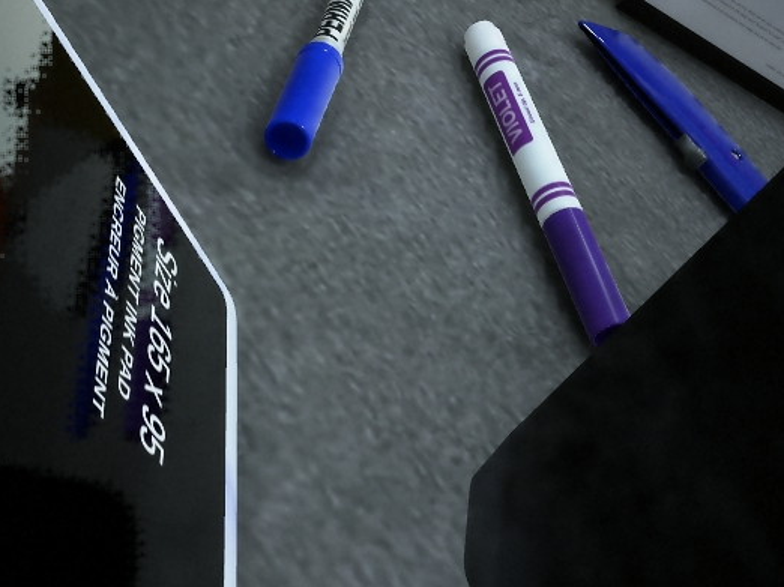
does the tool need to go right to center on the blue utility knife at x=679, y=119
Yes
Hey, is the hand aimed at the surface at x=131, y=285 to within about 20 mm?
Yes
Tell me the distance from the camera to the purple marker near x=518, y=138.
350 mm
